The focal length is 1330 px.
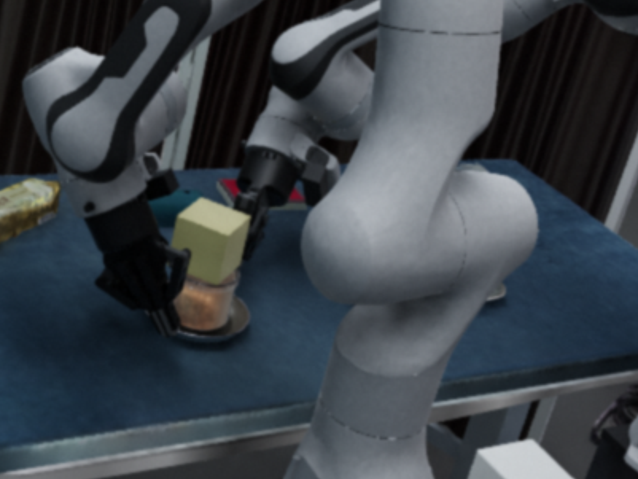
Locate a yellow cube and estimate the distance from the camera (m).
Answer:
(213, 258), 1.604 m

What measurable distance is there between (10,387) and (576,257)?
988 mm

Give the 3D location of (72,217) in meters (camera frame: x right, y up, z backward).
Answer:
(-0.341, 0.031, -1.834)

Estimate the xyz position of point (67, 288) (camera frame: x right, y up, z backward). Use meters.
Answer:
(-0.316, -0.062, -1.665)

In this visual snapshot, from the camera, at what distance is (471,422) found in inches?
90.83

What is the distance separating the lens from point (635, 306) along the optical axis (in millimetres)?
1985

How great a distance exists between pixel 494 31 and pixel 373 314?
298 millimetres

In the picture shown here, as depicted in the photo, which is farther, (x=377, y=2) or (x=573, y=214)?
(x=573, y=214)

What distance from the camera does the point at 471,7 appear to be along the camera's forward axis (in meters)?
1.134

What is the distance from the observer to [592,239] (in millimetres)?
2167

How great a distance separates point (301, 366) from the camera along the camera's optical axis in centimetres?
162.9

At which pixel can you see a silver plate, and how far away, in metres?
(239, 309), 1.698 metres

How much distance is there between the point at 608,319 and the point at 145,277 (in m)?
0.739

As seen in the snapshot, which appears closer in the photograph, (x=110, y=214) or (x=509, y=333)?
(x=110, y=214)

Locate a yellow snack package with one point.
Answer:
(31, 206)

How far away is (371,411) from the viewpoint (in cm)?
126.3

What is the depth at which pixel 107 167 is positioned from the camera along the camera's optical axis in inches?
53.27

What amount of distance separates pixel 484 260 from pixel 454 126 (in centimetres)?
13.8

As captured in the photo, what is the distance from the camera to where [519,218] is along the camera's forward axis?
1.246m

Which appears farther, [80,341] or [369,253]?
[80,341]
